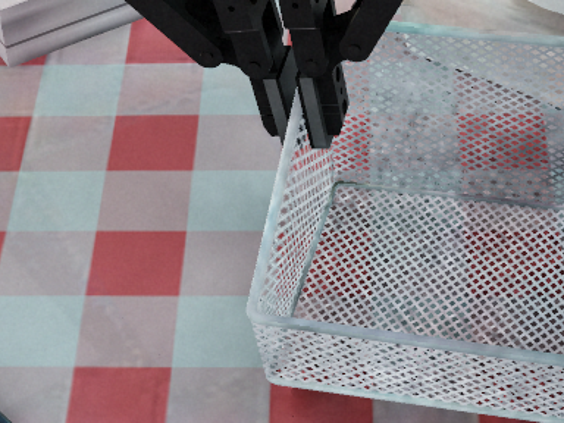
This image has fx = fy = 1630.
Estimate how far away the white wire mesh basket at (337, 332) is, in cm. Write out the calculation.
Real size ~ 14.9 cm
Opposite edges: (419, 405), (453, 26)
Size in pixels = sqrt((453 - 419)**2 + (405 - 26)**2) = 381 px
Depth = focal length * real size / size in pixels = 1630 * 14.9 / 381 = 63.7 cm
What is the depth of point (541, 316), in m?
0.641
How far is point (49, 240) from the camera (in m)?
0.723
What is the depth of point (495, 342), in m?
0.632
